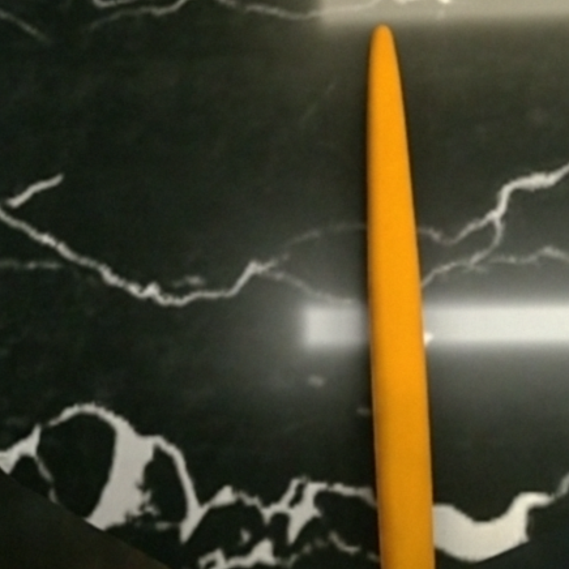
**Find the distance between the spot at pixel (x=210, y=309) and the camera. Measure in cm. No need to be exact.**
15 centimeters, roughly.

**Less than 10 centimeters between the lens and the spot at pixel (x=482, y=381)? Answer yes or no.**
No

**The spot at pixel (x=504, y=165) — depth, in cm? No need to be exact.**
Around 15 centimeters.

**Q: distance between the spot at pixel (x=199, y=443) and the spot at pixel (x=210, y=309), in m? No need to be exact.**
Estimated: 0.02 meters.

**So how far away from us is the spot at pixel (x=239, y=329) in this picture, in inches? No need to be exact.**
Roughly 6 inches.

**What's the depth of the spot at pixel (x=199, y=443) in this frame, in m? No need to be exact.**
Its depth is about 0.15 meters.

